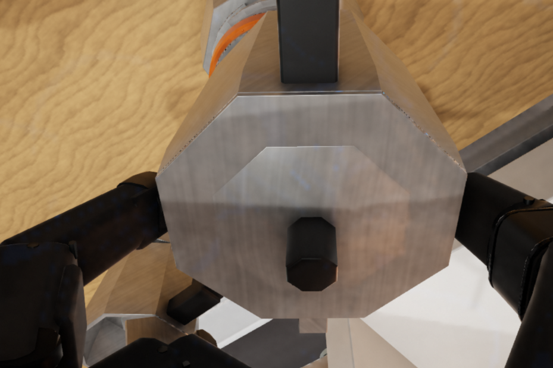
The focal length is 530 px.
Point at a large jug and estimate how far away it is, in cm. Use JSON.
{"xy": [348, 193], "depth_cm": 12.9}
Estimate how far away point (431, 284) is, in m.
0.295
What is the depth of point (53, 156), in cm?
31.3
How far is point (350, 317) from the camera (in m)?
0.160
